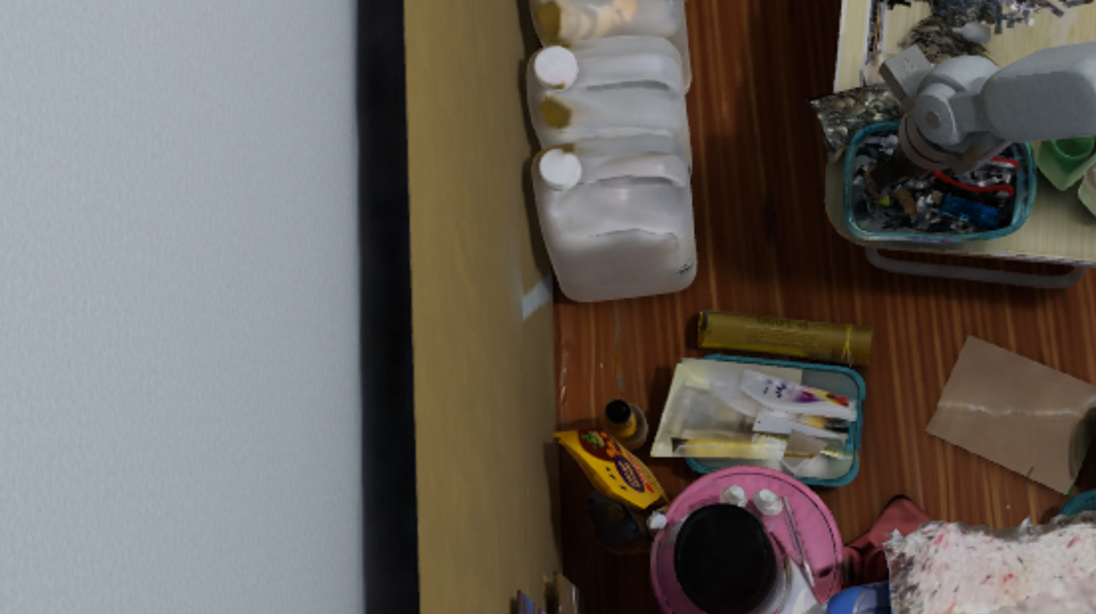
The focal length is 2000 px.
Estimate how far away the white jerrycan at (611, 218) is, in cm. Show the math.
Real size ≈ 18.1 cm
Edge pixels: (541, 227), (691, 209)
Apparent size = √((691 − 541)² + (227 − 209)²) = 151 px
Distance = focal length × real size ÷ apparent size = 2000 × 18.1 ÷ 151 = 239.7 cm
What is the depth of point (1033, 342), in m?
2.585
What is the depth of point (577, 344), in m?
2.625
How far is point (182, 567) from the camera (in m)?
1.077
